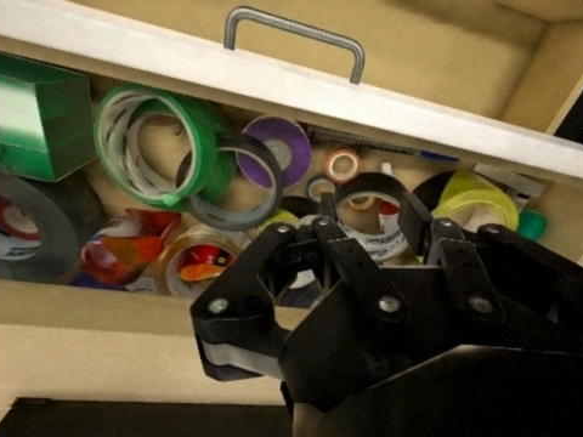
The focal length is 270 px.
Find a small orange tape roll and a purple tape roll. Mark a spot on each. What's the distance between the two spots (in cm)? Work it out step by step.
Small orange tape roll: pixel (345, 152), depth ≈ 28.0 cm
Purple tape roll: pixel (292, 141), depth ≈ 26.2 cm
Gap in the image plane ≈ 5.3 cm
Depth gap = 28.0 - 26.2 = 1.8 cm
Distance = sqrt(gap in the image plane^2 + depth gap^2) = sqrt(5.3^2 + 1.8^2) = 5.6 cm
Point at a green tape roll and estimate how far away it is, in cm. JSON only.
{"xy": [119, 163], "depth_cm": 23.1}
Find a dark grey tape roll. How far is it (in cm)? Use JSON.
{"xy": [238, 141], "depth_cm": 23.2}
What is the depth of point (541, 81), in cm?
37.6
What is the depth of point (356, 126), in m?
0.203
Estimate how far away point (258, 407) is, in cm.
24.6
